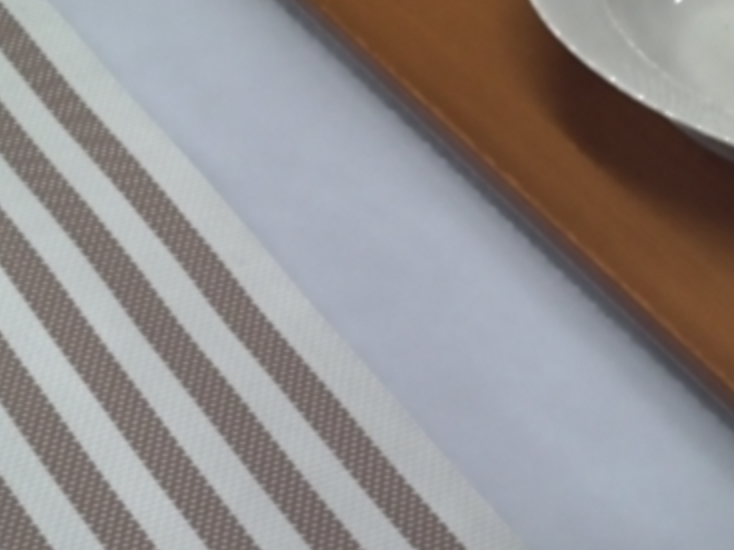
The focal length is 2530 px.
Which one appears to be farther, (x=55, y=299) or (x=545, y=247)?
(x=545, y=247)

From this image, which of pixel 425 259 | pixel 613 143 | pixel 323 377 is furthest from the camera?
pixel 613 143

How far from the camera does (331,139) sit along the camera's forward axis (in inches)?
29.37

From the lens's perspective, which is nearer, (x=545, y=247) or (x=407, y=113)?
(x=545, y=247)

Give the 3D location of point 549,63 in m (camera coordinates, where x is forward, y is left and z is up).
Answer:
(0.786, -0.056, 0.066)

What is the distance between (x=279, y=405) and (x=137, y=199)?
93mm

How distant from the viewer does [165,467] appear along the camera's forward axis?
2.041ft

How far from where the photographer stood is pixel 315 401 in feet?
2.126

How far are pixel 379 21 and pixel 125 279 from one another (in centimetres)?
15.8

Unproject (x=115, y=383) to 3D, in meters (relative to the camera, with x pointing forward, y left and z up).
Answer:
(0.644, 0.064, -0.028)

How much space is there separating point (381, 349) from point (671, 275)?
0.090 m

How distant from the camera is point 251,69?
0.772m

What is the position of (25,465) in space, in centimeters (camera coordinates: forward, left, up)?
(61.7, 8.4, -4.6)

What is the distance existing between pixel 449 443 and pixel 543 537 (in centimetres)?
3.9

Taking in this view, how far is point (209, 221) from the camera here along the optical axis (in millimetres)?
703

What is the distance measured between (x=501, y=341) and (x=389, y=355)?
3.2 centimetres

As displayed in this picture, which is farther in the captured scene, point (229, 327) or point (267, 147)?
point (267, 147)

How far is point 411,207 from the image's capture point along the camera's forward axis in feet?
2.372

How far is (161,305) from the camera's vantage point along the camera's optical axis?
26.46 inches

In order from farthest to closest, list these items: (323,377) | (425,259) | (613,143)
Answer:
(613,143) > (425,259) > (323,377)

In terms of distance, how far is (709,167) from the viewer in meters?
0.750

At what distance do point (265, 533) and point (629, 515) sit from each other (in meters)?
0.092

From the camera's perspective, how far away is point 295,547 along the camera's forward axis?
1.983ft
